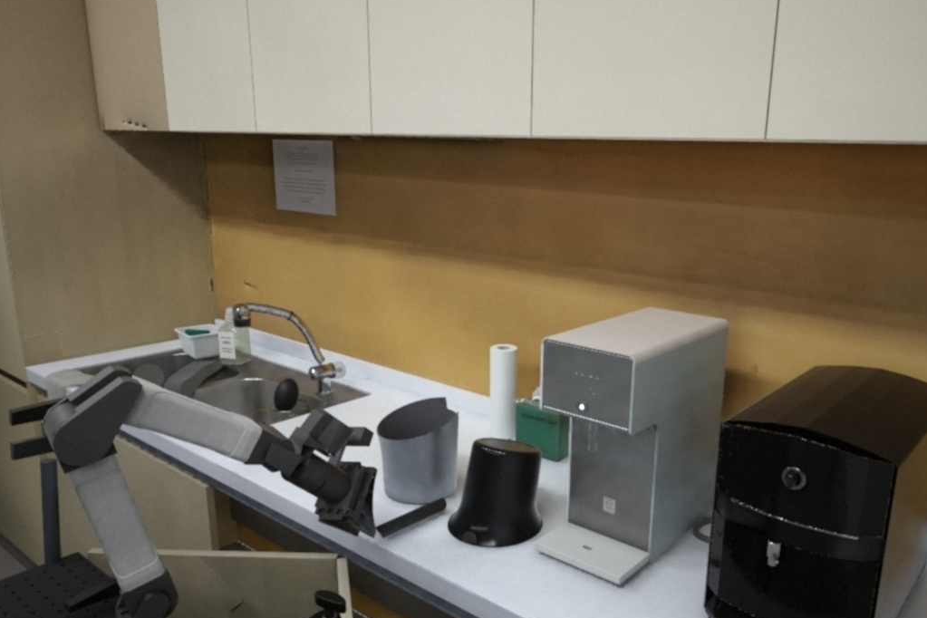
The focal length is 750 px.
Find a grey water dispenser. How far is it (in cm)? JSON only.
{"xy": [655, 437], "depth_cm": 120.5}
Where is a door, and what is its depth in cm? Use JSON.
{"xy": [458, 16], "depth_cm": 134.9}
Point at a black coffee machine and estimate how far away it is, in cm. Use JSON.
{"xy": [841, 584], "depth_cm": 95.8}
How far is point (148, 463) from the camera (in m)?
1.867
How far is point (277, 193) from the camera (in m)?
2.331
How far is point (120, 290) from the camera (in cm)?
242.3
